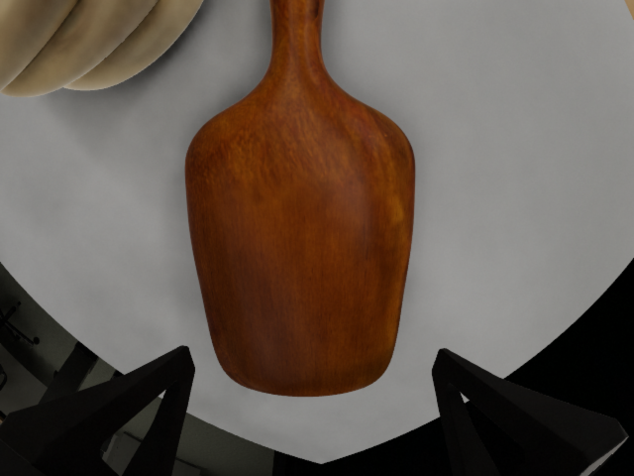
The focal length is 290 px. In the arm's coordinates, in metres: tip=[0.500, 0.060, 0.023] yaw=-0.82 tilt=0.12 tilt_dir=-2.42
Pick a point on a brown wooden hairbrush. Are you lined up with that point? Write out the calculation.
Brown wooden hairbrush: pixel (298, 167)
Spot straight below the gripper: (313, 356)
Gap right in the image ≈ -0.005 m
Gap up in the image ≈ 0.072 m
Image right, in the arm's axes = (cos(yaw), sin(yaw)) = (cos(-0.82), sin(-0.82)) = (0.682, -0.731)
Image up, in the arm's axes = (-sin(yaw), cos(yaw)) = (0.731, 0.682)
Move = gap right × image right + gap up × image up = -0.005 × (0.682, -0.731) + 0.072 × (0.731, 0.682) = (0.049, 0.053) m
Target = tip + move = (0.500, 0.060) + (0.049, 0.053) = (0.549, 0.113) m
Distance to move = √(0.049² + 0.053²) = 0.072 m
Lined up (within 0.02 m)? 0.072 ≥ 0.02, so no
